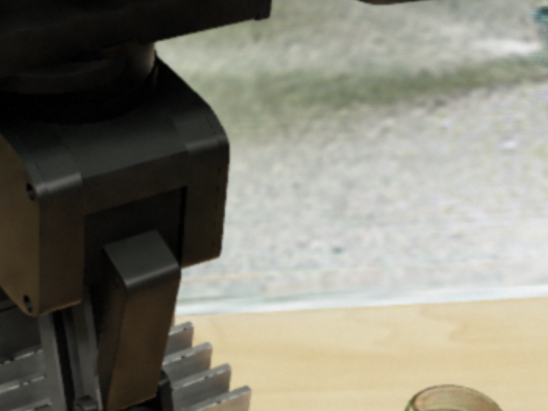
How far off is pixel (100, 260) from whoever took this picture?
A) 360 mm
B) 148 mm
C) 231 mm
A) 360 mm
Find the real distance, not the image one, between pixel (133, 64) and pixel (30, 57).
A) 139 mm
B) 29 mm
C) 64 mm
B) 29 mm
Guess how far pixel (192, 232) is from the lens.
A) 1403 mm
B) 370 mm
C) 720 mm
B) 370 mm
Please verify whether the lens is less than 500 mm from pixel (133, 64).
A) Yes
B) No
A) Yes
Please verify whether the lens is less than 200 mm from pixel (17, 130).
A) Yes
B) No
B) No
